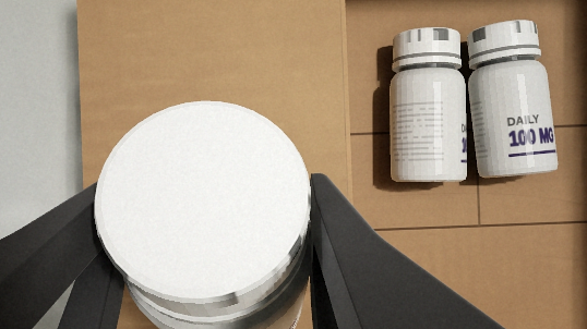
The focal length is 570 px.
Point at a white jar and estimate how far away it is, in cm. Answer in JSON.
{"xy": [503, 124], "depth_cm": 28.4}
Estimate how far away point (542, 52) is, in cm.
32.1
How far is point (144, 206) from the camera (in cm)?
8.8
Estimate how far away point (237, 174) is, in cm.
9.1
